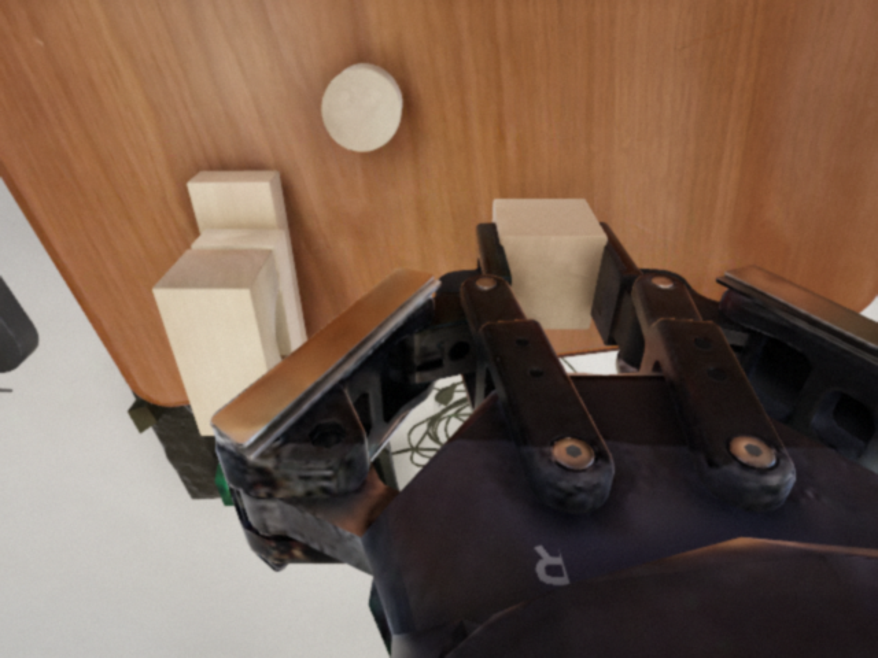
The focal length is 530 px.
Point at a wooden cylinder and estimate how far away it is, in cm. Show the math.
Location: (368, 96)
Edges: (332, 138), (392, 78)
Size in the image = √((392 - 332)² + (138 - 78)²) = 85 px
Real size ≈ 2.8 cm
Distance from the camera = focal length · real size / size in the image = 530 · 2.8 / 85 = 17.5 cm
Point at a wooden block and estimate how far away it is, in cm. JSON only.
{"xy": [286, 300], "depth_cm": 19.8}
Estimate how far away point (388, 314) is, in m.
0.106
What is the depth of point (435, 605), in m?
0.064
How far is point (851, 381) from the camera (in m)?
0.101
